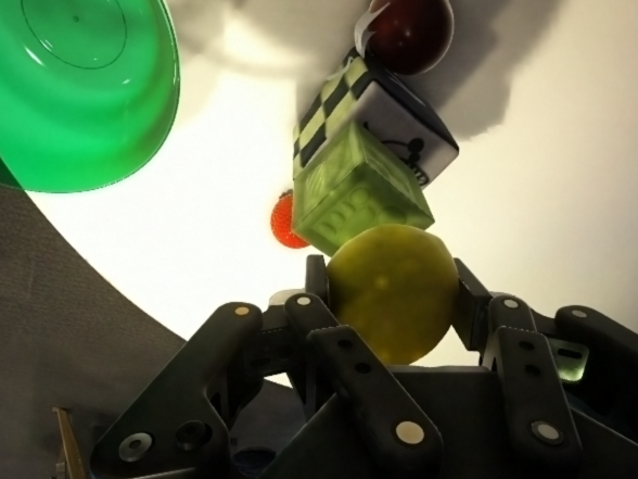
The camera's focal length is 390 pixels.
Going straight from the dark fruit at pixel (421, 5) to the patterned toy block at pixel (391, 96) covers 5 centimetres.
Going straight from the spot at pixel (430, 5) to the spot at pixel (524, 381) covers 21 centimetres.
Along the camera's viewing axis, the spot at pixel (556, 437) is 7 centimetres out.
